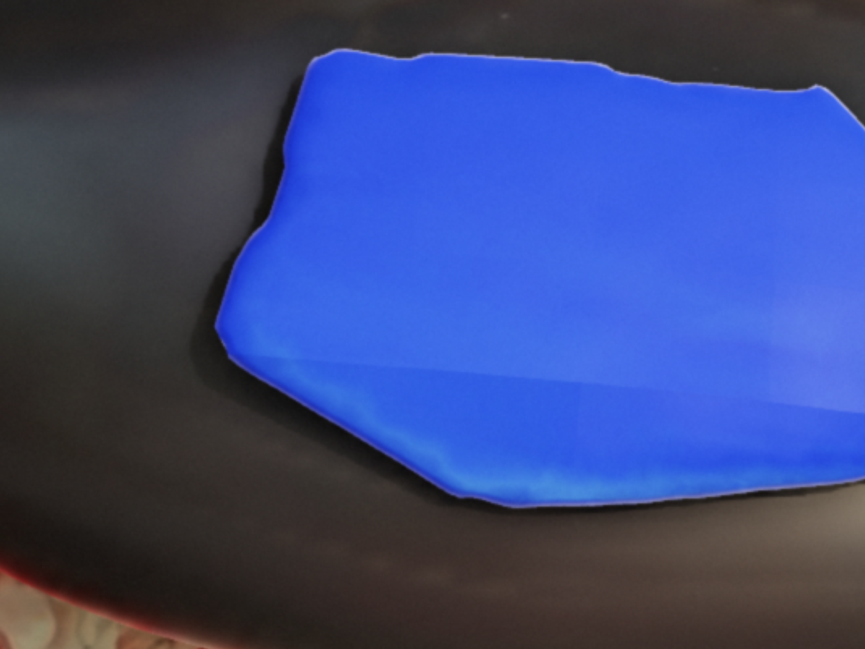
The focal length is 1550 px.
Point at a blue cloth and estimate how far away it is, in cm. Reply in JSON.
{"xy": [802, 352], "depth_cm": 57.7}
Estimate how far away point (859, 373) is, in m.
0.576
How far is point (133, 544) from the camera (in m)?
0.622
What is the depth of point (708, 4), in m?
0.666
